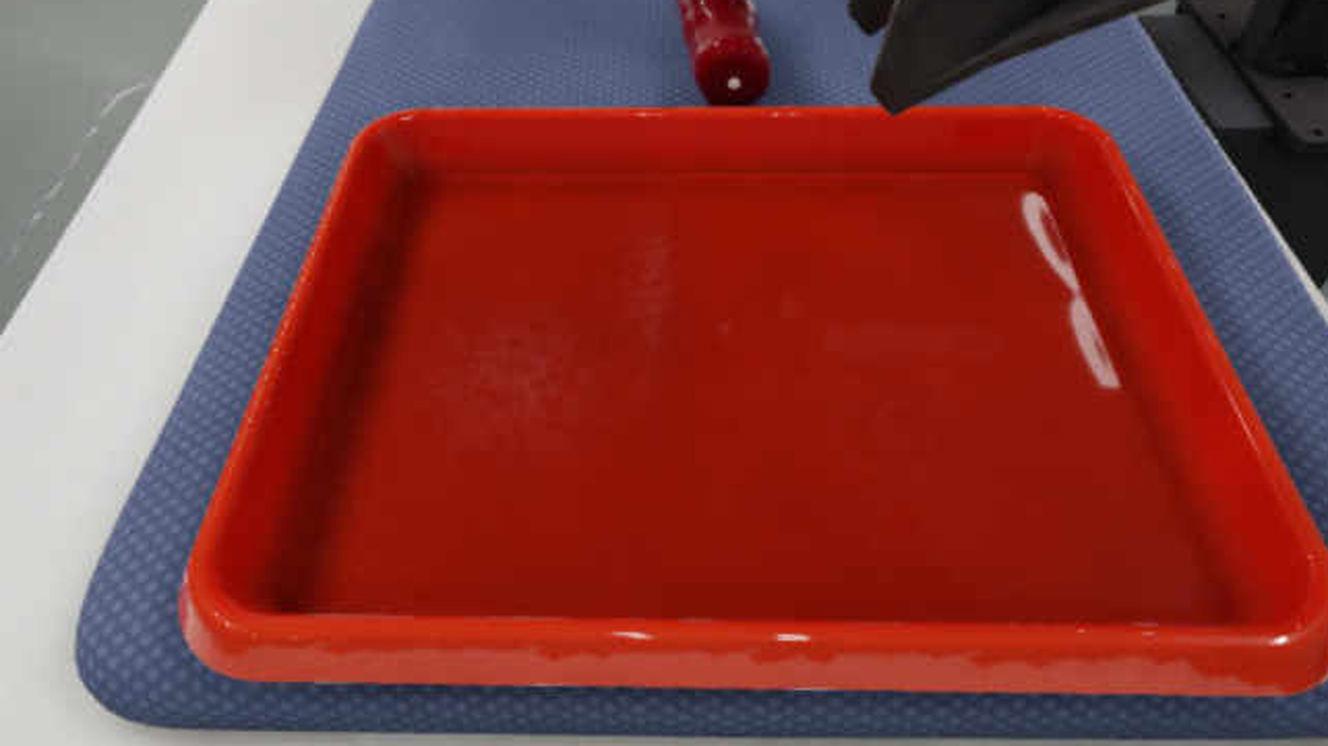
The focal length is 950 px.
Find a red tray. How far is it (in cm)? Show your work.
Position in the image: (760, 503)
Endpoints: (254, 388), (1251, 402)
Span in the image = √((1251 - 254)² + (402 - 388)²) = 997 px
Physical span ≈ 33.5 cm
Depth = focal length · physical span / span in the image = 950 · 33.5 / 997 = 31.9 cm
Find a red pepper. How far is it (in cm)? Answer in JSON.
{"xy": [722, 23], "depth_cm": 46.3}
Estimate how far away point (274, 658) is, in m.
0.265
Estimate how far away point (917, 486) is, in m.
0.322
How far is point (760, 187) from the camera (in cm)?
43.3
